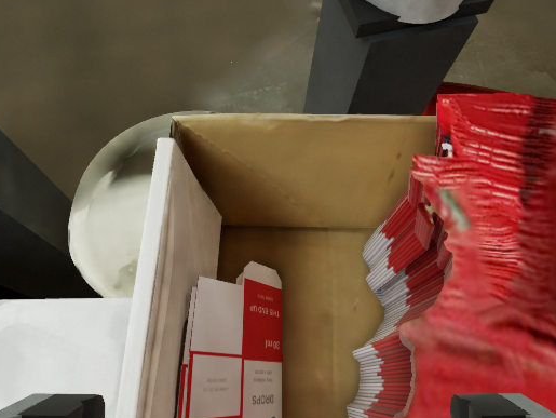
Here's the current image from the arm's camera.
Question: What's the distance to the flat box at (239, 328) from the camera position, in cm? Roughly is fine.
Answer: About 32 cm

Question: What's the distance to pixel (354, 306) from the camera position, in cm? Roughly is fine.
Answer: About 38 cm

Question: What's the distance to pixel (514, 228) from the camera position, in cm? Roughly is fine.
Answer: About 23 cm

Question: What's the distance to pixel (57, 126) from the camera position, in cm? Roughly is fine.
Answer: About 149 cm

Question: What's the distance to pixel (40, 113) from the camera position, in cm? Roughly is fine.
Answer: About 151 cm

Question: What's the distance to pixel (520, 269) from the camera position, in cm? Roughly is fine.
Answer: About 22 cm

